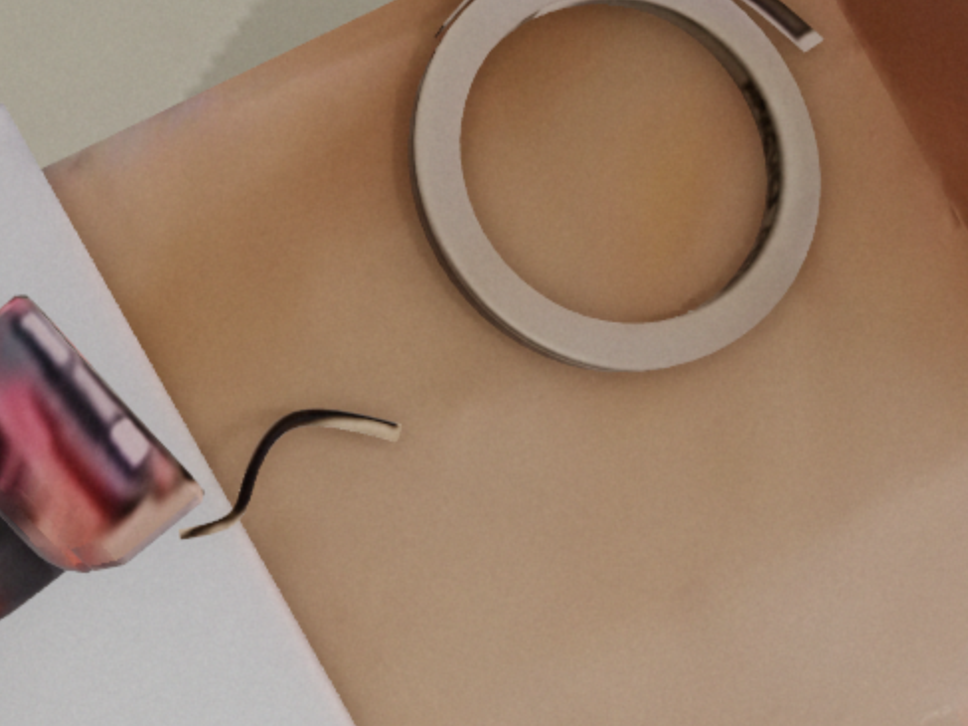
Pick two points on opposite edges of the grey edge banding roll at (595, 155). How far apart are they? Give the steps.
True span ≈ 23.7 cm
Edges: (407, 153), (818, 158)
Span in pixels = sqrt((818 - 407)^2 + (158 - 153)^2) = 411 px
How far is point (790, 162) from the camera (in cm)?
74.4
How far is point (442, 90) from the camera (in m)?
0.70
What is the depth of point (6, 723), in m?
0.59
